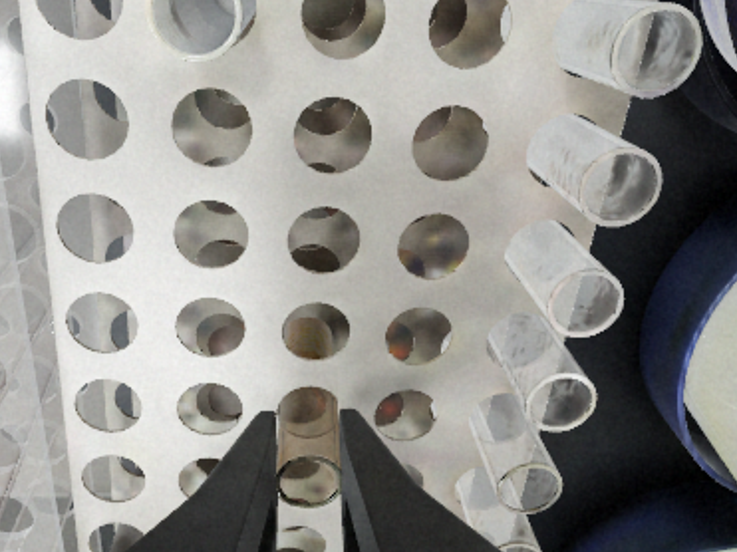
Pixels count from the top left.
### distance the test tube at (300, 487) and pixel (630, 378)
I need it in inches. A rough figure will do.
5 in

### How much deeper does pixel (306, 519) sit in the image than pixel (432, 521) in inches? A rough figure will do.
3 in

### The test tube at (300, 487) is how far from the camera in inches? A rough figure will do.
4 in

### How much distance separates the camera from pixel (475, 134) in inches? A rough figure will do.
5 in

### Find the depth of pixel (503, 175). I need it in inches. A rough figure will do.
4 in

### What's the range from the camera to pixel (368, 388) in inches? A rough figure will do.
5 in

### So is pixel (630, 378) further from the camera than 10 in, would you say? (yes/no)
no

